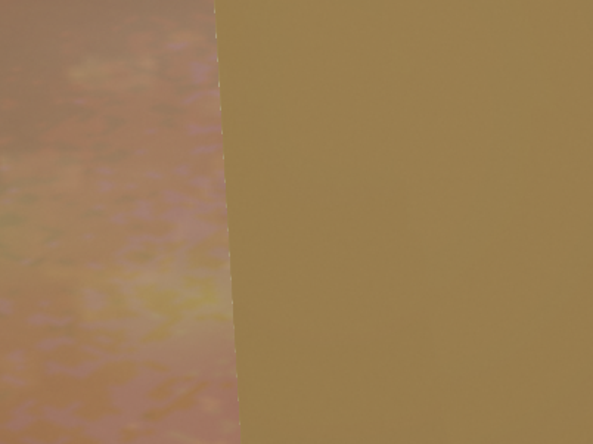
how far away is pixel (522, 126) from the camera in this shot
Maybe 237 cm.
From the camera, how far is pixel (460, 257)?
Looks like 244 cm.
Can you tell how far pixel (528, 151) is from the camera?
Around 237 cm.
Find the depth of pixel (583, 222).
Approximately 237 cm.
